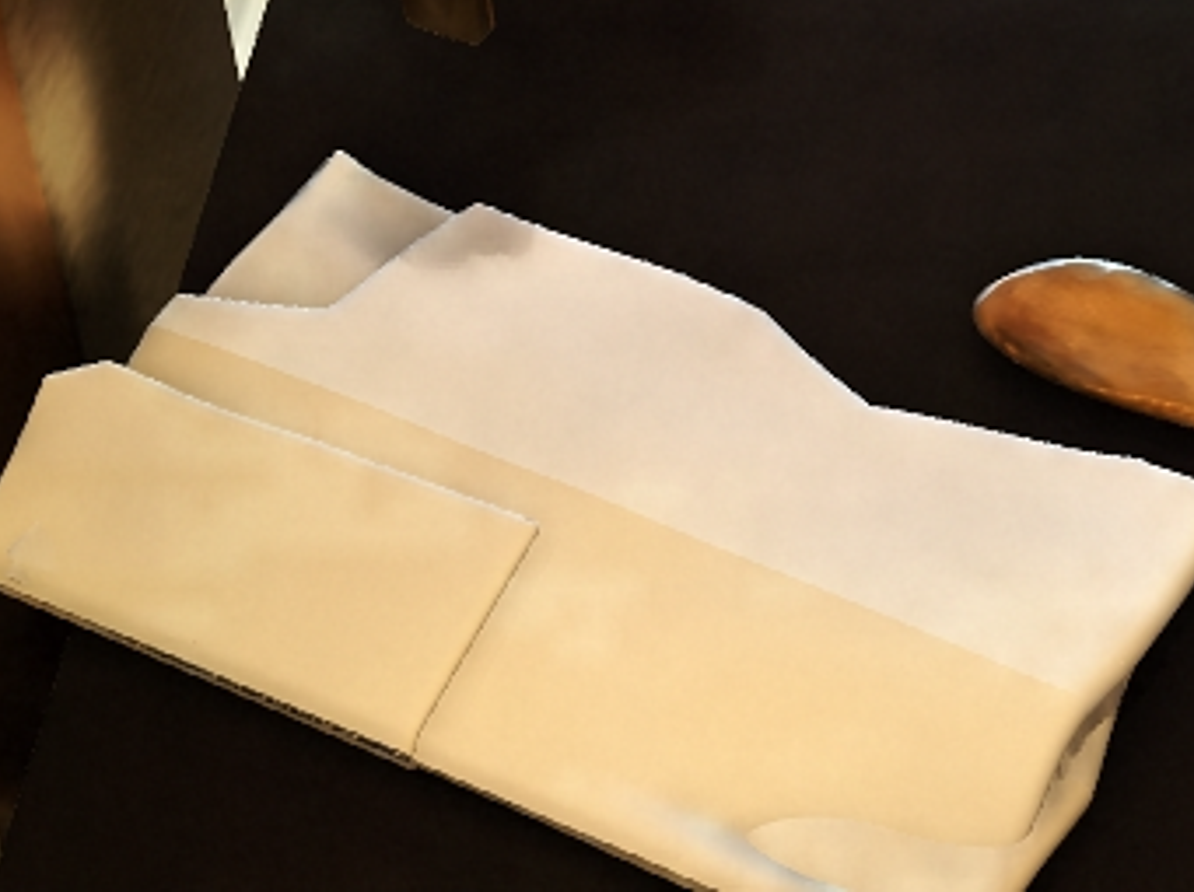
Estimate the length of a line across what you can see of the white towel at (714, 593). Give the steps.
Actual size ≈ 27.5 cm
Edges: (129, 364), (1105, 746)
Apparent size = √((1105 − 129)² + (746 − 364)²) = 1048 px
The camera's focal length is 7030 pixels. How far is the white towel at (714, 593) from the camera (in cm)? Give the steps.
Depth = focal length × actual size ÷ apparent size = 7030 × 27.5 ÷ 1048 = 184.5 cm
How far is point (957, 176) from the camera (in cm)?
186.6
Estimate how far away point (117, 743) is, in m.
1.780
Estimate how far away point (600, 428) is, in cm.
178.9
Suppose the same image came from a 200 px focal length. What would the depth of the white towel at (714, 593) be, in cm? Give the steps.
Depth = focal length × actual size ÷ apparent size = 200 × 27.5 ÷ 1048 = 5.2 cm
